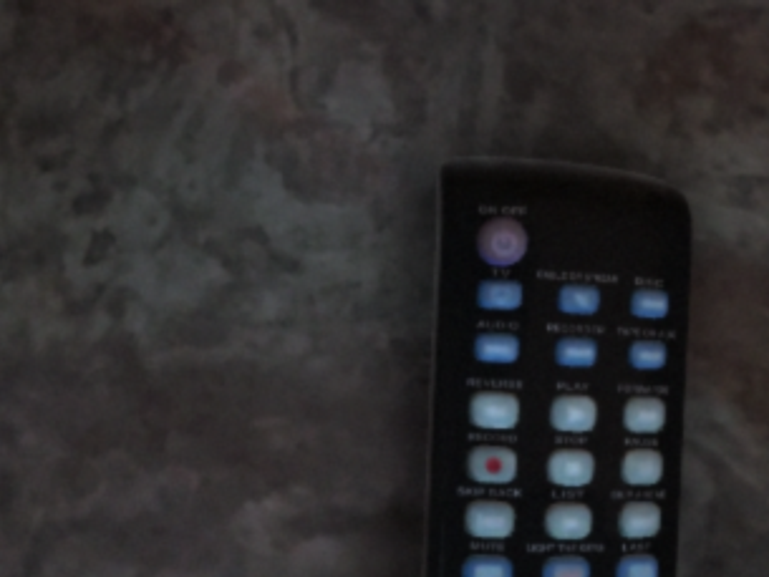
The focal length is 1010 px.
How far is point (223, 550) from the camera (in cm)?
19.2
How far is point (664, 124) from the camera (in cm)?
21.0
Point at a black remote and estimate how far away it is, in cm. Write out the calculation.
Position in the image: (535, 288)
Endpoints: (428, 414), (683, 424)
Size in the image = √((683 − 428)² + (424 − 414)²) = 255 px
Physical size ≈ 4.8 cm
Depth = focal length × physical size / size in the image = 1010 × 4.8 / 255 = 19.0 cm
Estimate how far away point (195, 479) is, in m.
0.191
